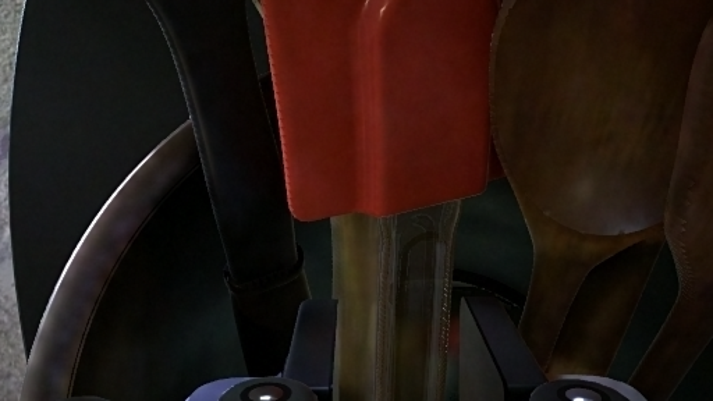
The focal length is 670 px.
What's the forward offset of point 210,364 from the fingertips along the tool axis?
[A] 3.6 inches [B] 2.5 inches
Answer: B
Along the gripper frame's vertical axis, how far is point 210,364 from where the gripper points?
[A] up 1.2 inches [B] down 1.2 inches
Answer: B
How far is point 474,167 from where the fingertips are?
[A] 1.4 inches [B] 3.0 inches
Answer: A
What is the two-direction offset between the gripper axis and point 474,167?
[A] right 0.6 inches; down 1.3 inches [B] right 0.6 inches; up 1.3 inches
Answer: B
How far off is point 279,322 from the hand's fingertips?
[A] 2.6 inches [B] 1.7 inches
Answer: B
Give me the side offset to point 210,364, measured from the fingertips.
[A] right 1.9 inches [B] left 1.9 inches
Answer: B
